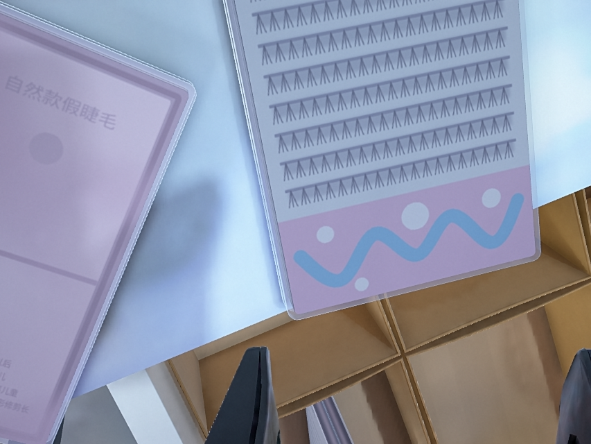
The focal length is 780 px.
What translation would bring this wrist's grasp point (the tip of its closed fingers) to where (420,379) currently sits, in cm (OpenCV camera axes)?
(6.2, 7.7, 38.5)

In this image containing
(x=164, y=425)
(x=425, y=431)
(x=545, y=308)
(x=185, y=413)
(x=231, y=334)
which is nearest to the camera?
(x=164, y=425)

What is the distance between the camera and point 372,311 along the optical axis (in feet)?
1.421

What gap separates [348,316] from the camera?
0.455 m

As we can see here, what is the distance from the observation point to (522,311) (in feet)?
1.356

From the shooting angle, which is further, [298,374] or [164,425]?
[298,374]

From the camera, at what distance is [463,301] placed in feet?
1.405

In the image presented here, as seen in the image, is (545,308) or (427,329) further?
(545,308)

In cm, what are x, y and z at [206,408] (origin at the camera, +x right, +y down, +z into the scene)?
(-4.7, 10.0, 42.1)

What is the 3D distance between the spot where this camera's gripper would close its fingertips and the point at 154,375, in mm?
257

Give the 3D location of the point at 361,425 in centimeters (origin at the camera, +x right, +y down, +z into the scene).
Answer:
(4.3, 13.2, 50.8)

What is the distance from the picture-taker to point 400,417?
512mm

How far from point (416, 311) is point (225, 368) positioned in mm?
114

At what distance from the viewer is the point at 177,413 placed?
37.7cm

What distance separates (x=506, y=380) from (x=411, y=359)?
7.2cm

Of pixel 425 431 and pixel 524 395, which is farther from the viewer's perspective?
pixel 524 395

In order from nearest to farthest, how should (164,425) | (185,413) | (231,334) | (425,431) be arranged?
(164,425)
(185,413)
(425,431)
(231,334)

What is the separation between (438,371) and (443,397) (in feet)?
0.065

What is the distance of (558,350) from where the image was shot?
0.516 meters

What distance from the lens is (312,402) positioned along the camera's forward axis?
15.96 inches

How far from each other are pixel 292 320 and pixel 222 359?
48mm

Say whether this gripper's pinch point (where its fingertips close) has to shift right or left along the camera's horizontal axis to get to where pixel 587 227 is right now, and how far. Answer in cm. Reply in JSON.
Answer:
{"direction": "right", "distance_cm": 13.4}

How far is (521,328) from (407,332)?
12.4 cm

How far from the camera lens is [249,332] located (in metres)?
0.471

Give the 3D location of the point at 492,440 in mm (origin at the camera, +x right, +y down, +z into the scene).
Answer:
(135, 149, 532)
